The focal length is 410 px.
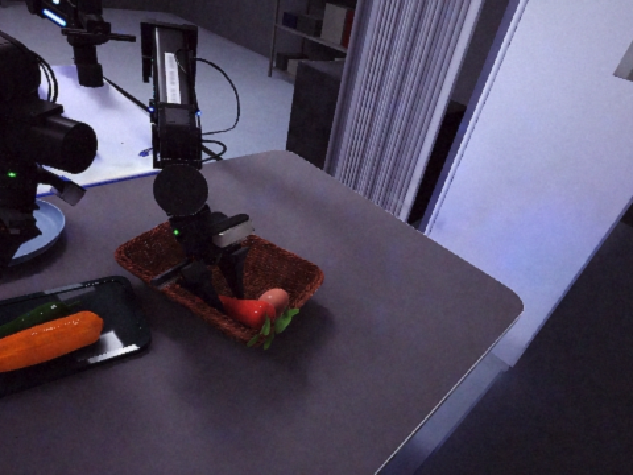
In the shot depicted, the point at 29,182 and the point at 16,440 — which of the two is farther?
the point at 29,182

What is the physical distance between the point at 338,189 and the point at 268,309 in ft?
1.866

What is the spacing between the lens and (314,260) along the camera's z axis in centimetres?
81.0

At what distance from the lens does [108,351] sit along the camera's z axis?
56.0 cm

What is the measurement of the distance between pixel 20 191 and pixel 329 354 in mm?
456

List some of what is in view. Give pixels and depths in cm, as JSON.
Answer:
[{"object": "corn", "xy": [30, 347], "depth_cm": 50.2}, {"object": "carrot", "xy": [264, 309], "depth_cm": 56.5}]

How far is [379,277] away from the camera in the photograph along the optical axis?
2.625 feet

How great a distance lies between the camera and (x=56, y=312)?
557 mm

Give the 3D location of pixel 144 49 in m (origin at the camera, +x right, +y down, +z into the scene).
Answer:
(-0.276, -0.303, 0.674)

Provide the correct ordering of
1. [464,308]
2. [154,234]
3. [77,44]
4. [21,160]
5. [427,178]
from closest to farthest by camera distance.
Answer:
[21,160] < [154,234] < [464,308] < [77,44] < [427,178]

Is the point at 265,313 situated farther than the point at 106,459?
Yes

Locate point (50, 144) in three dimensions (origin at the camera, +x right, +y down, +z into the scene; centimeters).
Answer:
(-29.4, -10.3, 46.8)

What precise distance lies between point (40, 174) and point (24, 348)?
0.210m

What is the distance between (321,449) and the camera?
503 mm

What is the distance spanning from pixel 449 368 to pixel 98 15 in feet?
4.128

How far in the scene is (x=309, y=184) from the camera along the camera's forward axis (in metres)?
1.074

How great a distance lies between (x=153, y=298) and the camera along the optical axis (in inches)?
25.90

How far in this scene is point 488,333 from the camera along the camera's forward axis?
2.372 ft
